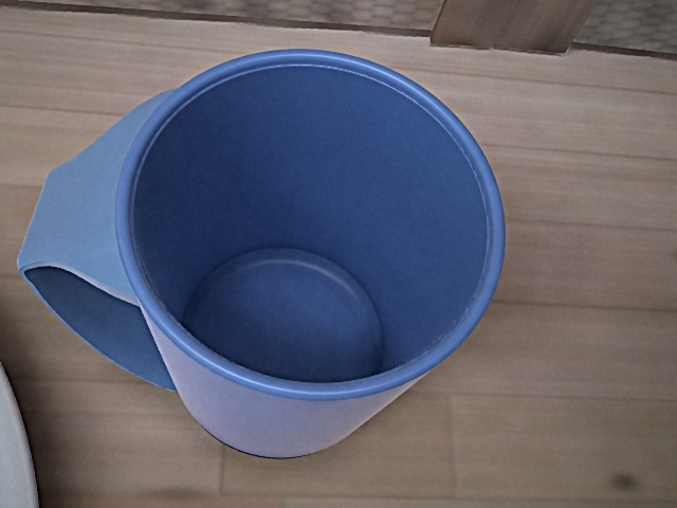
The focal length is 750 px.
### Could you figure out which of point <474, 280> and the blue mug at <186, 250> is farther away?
the blue mug at <186, 250>

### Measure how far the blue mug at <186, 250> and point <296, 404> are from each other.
approx. 8.1 cm

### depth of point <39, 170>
approx. 25.7 cm

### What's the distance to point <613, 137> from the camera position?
approx. 30.0 cm

